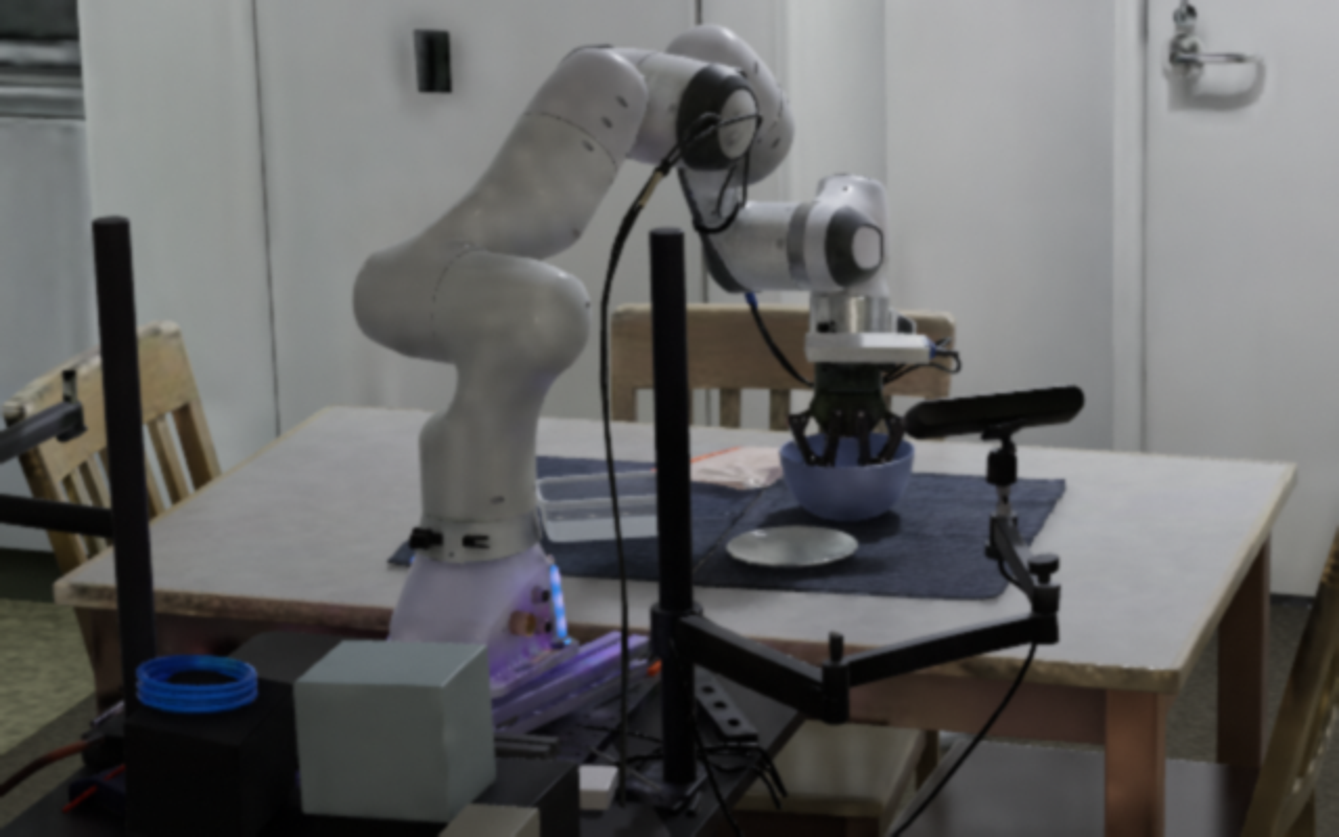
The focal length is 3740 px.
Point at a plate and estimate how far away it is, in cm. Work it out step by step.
Position in the image: (750, 545)
Opposite edges: (728, 546), (857, 546)
Size in the image = 857 - 728 = 129 px
Actual size ≈ 13.8 cm
Distance from the camera = focal length * actual size / size in the image = 3740 * 13.8 / 129 = 400.1 cm
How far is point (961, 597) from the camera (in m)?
3.840
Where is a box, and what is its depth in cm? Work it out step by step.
Position in the image: (365, 754)
Opposite edges: (297, 731), (493, 731)
Size in the image = 493 - 297 = 196 px
Actual size ≈ 16.5 cm
Distance from the camera = focal length * actual size / size in the image = 3740 * 16.5 / 196 = 314.8 cm
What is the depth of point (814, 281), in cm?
399.4
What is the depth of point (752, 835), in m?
4.197
